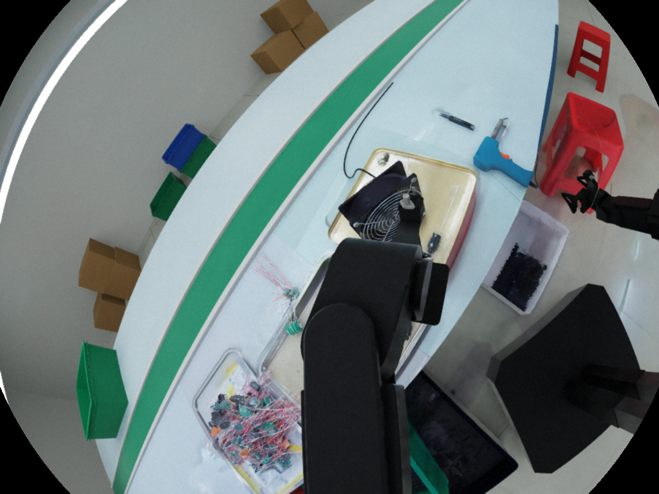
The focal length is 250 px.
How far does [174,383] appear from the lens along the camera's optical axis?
2.077 feet

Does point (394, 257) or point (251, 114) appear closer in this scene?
point (394, 257)

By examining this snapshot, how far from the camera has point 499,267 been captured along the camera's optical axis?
0.984 m

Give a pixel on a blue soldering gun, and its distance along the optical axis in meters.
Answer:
(502, 164), 0.406 meters

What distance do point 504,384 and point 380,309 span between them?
89.0 centimetres

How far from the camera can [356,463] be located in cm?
8.9

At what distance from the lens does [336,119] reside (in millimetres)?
701

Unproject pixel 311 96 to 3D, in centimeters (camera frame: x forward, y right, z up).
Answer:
(82.7, -7.1, 57.8)

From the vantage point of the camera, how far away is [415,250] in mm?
159

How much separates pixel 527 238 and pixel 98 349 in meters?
2.374

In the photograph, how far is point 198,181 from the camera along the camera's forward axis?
99.7cm

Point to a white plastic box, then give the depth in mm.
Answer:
(528, 228), 963 mm

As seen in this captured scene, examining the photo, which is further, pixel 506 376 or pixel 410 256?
pixel 506 376

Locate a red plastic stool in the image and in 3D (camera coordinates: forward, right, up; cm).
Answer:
(558, 167), at (77.3, 109.3, 38.0)

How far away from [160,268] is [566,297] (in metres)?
1.799

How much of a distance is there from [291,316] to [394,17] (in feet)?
4.755

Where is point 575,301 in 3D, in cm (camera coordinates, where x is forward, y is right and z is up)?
(58.1, 92.8, -20.5)

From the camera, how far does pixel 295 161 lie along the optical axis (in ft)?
2.339

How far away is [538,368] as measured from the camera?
583 mm

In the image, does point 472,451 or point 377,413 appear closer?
point 377,413
